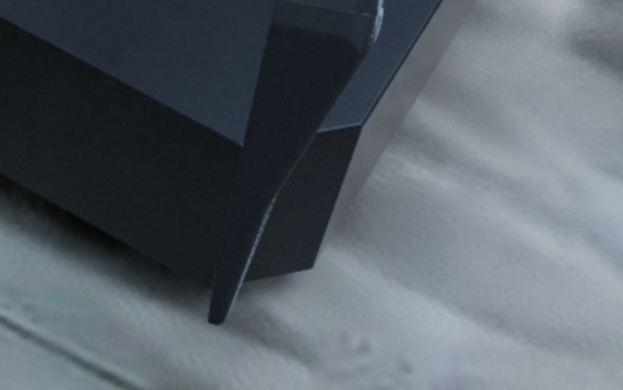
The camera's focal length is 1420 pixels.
Q1. Checking: how far is pixel (x=574, y=240) from my camera right now? Reply in plain English.
A1. Roughly 1.26m.

Q2. Checking: how far is pixel (x=110, y=195) from my camera right now? Reply in plain English.
A2. Roughly 1.09m.

Q3. Checking: how far is pixel (x=0, y=300) from my camera right now? Reply in plain English.
A3. Roughly 1.14m.

